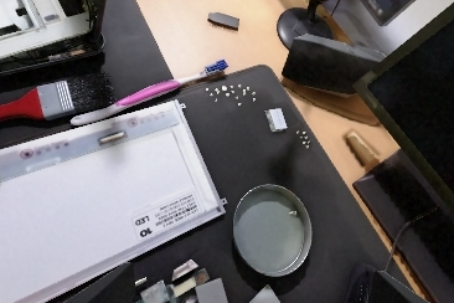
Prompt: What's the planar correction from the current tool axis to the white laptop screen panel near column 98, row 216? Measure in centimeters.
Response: It's 14.6 cm to the left and 6.9 cm down in the gripper's frame.

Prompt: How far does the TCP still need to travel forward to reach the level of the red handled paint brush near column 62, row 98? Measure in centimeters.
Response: About 18.8 cm.

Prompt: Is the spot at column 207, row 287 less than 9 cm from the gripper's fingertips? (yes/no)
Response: No

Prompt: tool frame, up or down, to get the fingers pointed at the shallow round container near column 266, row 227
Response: To aim directly at the shallow round container near column 266, row 227, the end effector must shift, in its own frame, down.

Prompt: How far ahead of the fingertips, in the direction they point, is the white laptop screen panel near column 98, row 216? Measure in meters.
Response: 0.134 m ahead.

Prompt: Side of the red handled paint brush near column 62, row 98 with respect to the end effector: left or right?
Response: Looks like left.

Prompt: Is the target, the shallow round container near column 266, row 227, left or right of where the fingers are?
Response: Right for the shallow round container near column 266, row 227.

